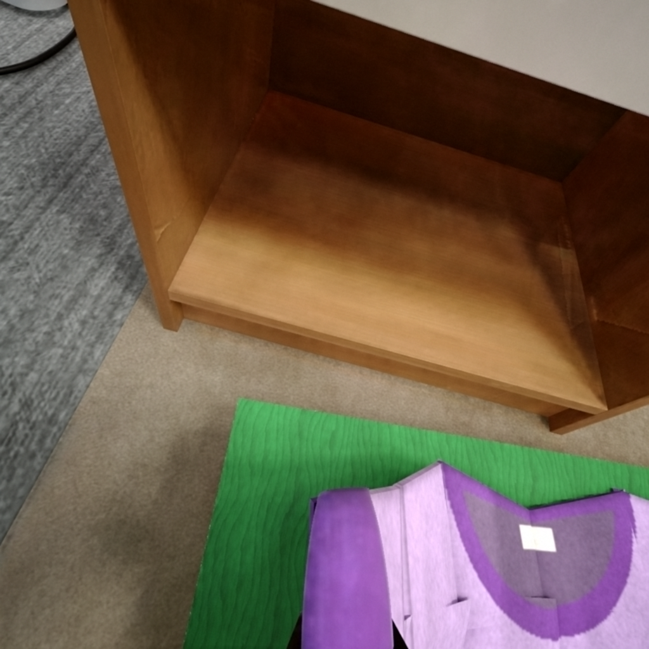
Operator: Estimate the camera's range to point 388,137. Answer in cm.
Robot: Its depth is about 46.2 cm.
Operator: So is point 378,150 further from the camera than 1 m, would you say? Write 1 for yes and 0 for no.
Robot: 0
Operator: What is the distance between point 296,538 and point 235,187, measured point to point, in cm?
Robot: Around 29.8 cm, point to point.
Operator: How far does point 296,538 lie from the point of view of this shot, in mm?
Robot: Somewhere near 221 mm.
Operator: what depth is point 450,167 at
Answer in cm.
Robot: It's about 45.8 cm away.
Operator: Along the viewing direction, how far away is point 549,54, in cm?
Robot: Estimated at 13.3 cm.
